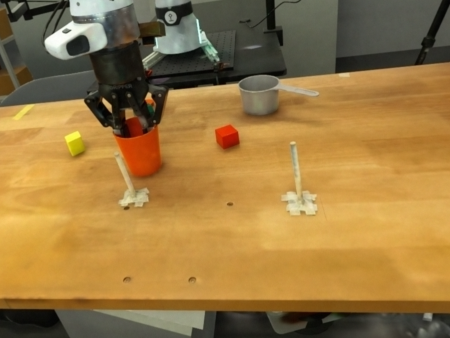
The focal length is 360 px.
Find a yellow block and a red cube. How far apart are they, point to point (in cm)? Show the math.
Yellow block: pixel (74, 141), depth: about 70.2 cm
Red cube: pixel (226, 140), depth: about 64.1 cm
Difference in the image plane: about 29.5 cm
Depth difference = 70.2 - 64.1 = 6.1 cm
Straight-line distance = sqrt(difference in the image plane^2 + depth difference^2) = sqrt(29.5^2 + 6.1^2) = 30.1 cm
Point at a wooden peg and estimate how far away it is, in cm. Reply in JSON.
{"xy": [130, 192], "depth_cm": 57.6}
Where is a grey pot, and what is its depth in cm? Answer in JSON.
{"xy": [260, 100], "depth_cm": 71.3}
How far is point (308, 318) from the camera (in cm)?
100.2
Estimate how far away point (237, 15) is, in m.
1.644
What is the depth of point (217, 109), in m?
0.794
